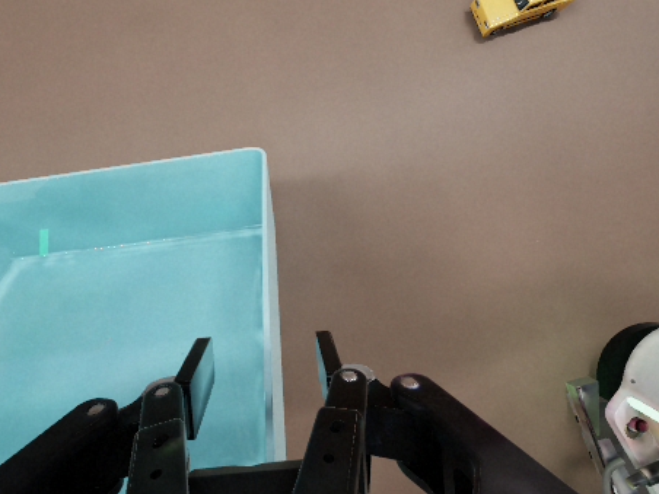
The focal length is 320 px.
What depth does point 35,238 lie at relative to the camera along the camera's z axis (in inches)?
12.06

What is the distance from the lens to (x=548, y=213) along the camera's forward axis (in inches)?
16.61

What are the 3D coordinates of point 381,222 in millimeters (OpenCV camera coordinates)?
(58, -35, 403)

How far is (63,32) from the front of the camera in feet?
1.157

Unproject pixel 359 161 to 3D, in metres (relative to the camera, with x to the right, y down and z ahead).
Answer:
(0.033, -0.112, 0.398)

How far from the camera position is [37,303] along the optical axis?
0.958 ft

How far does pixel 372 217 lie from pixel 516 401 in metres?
0.266

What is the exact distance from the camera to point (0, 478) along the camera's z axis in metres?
0.073

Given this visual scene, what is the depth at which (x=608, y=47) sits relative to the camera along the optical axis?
1.382 feet

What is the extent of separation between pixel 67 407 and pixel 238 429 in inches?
5.43

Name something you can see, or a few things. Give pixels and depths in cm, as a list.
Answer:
- yellow toy car [508, 2]: 37.9 cm

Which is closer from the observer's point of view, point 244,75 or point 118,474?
point 118,474

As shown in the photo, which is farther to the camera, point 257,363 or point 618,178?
point 618,178

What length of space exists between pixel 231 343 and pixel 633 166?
50.8cm

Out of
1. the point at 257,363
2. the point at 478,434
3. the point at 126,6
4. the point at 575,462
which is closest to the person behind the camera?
the point at 478,434

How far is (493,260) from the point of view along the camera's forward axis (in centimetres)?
41.8

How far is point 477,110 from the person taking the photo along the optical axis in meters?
0.409

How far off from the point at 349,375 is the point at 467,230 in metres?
0.344
